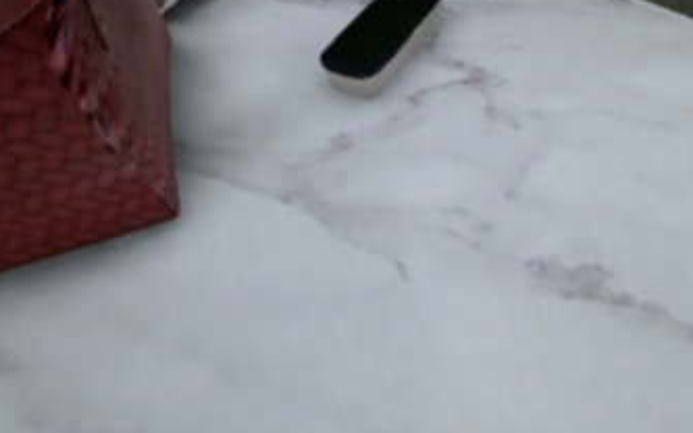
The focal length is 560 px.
what is distance of point 477,427 to the camera
[inches]
10.4 inches

Identify whichever of point 198,286 and point 334,69 lies farther from the camera.
point 334,69

Which would the camera see as farther away: point 604,411 or point 292,304?
point 292,304

Estimate the camera's range to point 639,317. [inches]
11.0 inches

From the camera, how far is point 273,109? [inches]
16.6 inches

Point 334,69 to point 604,411, how far? [inches]
10.9 inches

